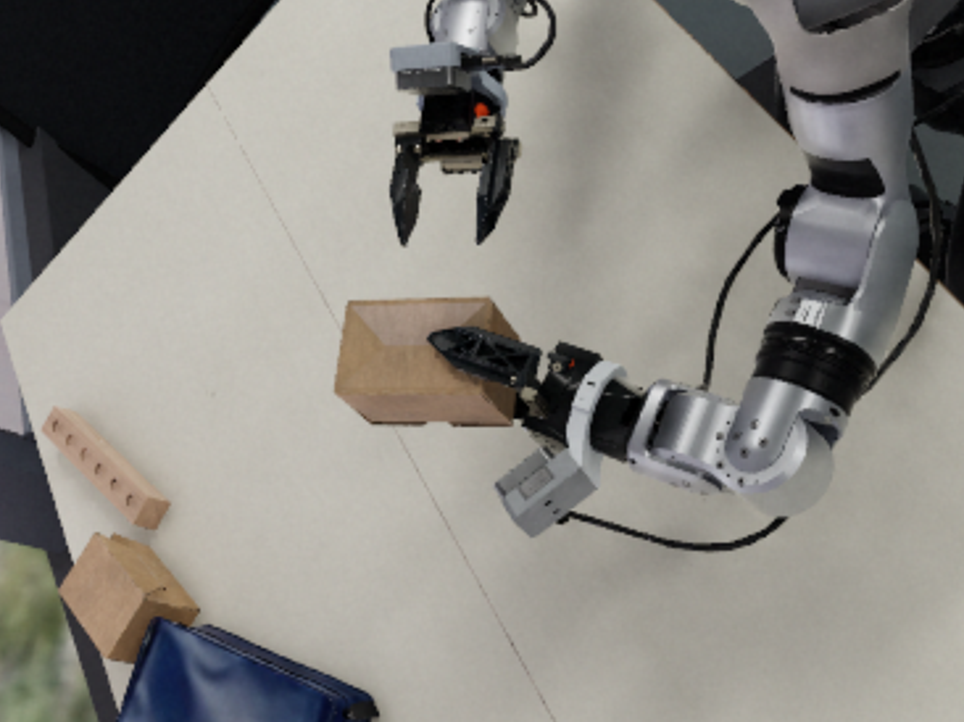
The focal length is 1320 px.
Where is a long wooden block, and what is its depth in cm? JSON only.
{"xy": [106, 470], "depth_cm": 129.0}
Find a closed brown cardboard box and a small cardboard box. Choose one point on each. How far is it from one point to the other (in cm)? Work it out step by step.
Closed brown cardboard box: at (111, 596), depth ~ 116.5 cm
Small cardboard box: at (399, 364), depth ~ 84.8 cm
Gap in the image plane ~ 33.5 cm
Depth gap = 116.5 - 84.8 = 31.7 cm
Total distance = sqrt(gap in the image plane**2 + depth gap**2) = sqrt(33.5**2 + 31.7**2) = 46.1 cm
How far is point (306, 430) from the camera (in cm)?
117.8
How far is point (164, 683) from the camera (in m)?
1.112
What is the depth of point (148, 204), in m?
1.443
